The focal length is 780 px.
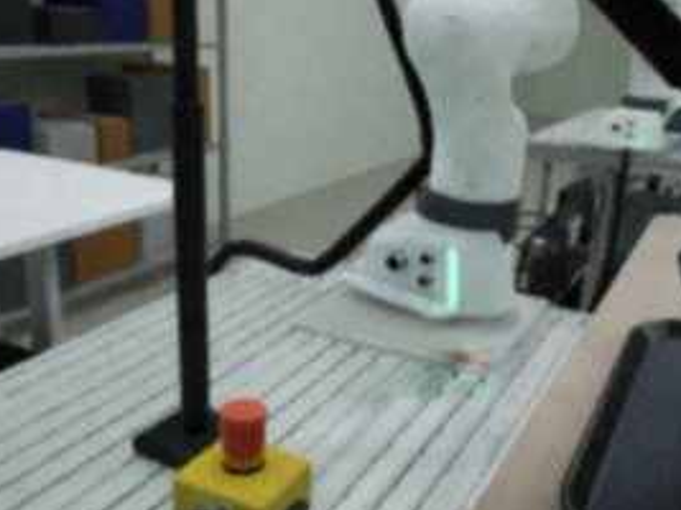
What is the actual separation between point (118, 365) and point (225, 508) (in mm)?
344

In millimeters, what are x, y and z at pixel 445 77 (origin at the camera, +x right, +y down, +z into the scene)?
(112, -188, 834)

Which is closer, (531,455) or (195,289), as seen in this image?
(531,455)

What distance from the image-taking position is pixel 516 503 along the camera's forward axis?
41.0cm

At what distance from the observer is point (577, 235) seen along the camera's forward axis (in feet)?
6.93

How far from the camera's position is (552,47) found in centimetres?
90.3

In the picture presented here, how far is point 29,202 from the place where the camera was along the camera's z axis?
1.41m

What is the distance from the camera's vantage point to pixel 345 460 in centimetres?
67.7

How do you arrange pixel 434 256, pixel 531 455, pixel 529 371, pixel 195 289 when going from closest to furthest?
pixel 531 455, pixel 195 289, pixel 529 371, pixel 434 256

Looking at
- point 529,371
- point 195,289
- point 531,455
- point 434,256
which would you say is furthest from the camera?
point 434,256

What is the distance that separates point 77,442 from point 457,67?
52.0 cm

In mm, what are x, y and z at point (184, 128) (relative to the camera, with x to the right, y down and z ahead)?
(-115, -93, 589)

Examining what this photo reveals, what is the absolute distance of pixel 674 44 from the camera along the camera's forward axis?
0.936 feet

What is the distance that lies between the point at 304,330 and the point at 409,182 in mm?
238

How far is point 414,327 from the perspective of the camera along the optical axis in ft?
3.06

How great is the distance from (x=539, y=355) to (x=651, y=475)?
468 mm

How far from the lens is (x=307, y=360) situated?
0.86m

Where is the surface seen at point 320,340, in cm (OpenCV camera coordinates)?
(-2.3, 10.1, 91.5)

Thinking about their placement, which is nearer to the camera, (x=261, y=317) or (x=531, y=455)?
(x=531, y=455)

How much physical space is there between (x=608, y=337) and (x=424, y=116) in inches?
17.22

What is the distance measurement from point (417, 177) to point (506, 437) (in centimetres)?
39.5

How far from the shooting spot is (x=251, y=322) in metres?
0.96
